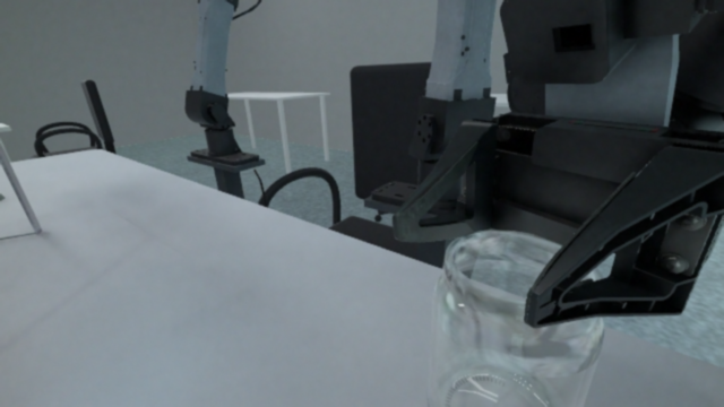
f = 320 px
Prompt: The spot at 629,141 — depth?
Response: ~12.8 cm

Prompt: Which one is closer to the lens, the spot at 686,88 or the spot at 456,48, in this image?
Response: the spot at 686,88

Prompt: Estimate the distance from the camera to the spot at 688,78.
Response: ~16.3 cm

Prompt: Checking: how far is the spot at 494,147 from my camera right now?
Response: ~17.8 cm

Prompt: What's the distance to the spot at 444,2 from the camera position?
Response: ~34.1 cm

